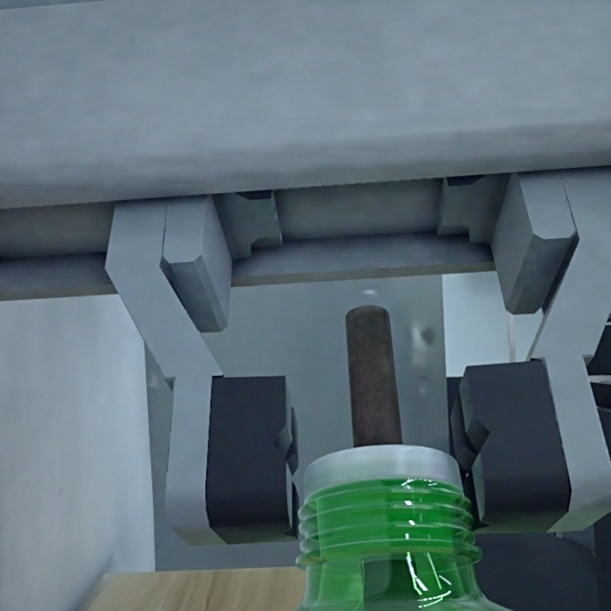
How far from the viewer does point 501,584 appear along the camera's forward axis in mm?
1117

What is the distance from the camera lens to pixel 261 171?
0.09 meters

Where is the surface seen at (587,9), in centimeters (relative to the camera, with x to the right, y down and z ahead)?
(4.3, -4.5, 10.0)

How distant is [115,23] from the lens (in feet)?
0.35

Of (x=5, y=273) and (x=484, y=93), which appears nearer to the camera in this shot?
(x=484, y=93)

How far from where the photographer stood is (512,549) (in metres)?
1.30

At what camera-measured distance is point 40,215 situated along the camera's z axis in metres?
0.11

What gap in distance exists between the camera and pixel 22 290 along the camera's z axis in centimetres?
11.7

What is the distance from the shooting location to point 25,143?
9.4 centimetres

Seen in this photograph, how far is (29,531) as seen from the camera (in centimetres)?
45.6

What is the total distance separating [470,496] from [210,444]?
0.03 metres

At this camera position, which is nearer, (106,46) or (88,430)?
(106,46)

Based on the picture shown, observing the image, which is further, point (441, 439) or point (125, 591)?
point (441, 439)

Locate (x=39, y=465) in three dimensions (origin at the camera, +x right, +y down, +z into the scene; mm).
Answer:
(-197, 118, 480)

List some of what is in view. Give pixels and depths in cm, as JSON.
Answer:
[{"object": "green liquid bottle", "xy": [382, 524], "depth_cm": 7.4}]

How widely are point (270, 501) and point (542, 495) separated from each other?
0.03 m

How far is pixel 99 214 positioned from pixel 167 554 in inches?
34.75

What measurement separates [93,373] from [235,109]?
0.58 meters
